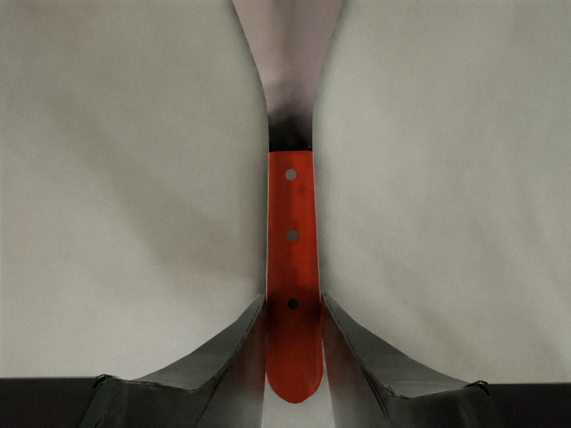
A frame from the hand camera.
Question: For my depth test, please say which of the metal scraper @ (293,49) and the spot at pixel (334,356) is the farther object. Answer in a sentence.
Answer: Of the two, the metal scraper @ (293,49) and the spot at pixel (334,356), the farther is the metal scraper @ (293,49).

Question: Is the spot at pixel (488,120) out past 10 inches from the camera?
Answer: No

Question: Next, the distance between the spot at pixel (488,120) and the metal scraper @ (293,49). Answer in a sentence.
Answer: Taking depth into account, the spot at pixel (488,120) and the metal scraper @ (293,49) are 4 inches apart.

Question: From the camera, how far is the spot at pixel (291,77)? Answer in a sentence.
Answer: The camera sees the spot at pixel (291,77) at a depth of 6 inches.

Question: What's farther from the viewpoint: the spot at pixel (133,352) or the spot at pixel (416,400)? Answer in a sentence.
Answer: For the spot at pixel (133,352) versus the spot at pixel (416,400), the deeper object is the spot at pixel (133,352).

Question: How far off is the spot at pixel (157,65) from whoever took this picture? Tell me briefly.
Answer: The depth of the spot at pixel (157,65) is 7 inches.

